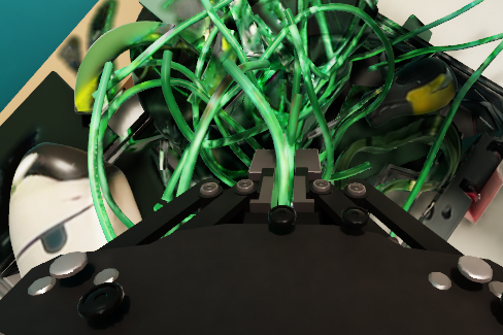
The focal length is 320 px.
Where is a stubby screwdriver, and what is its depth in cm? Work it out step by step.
Position in the image: (426, 81)
Edge pixels: (402, 68), (415, 114)
Apparent size = √((415 - 402)² + (114 - 68)²) = 48 px
True size ≈ 3.1 cm
Distance from the camera = focal length · true size / apparent size = 320 · 3.1 / 48 = 20.7 cm
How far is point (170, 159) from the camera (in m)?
0.243
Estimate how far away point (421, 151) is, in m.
0.215
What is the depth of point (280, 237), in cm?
6.8
